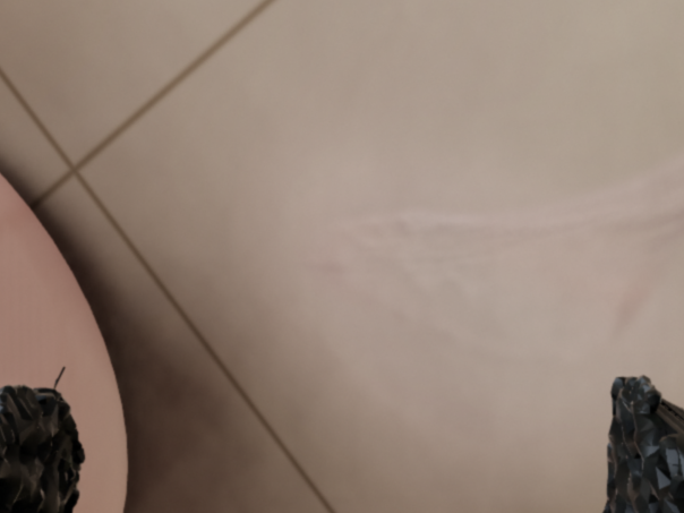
**Question:** Which sits further from the lens, pixel (640, 204) or pixel (253, 274)?
**Answer:** pixel (253, 274)

**Question:** Which sits further from the lens, pixel (659, 300) or pixel (241, 257)?
**Answer:** pixel (241, 257)

**Question:** Which sits further from the lens, pixel (625, 208) or pixel (142, 179)?
**Answer:** pixel (142, 179)

**Question:** Distance of pixel (659, 300) relative to pixel (241, 257) in m?
**Answer:** 0.176 m

**Question:** Judging from the image, how far is pixel (640, 204) from pixel (625, 208) in m?
**Answer:** 0.006 m

**Question:** Distance of pixel (0, 87) from camera < 0.2 m? (Y/N)
**Answer:** N

**Question:** How distant is pixel (253, 274) from pixel (0, 87) in m?
**Answer:** 0.147 m

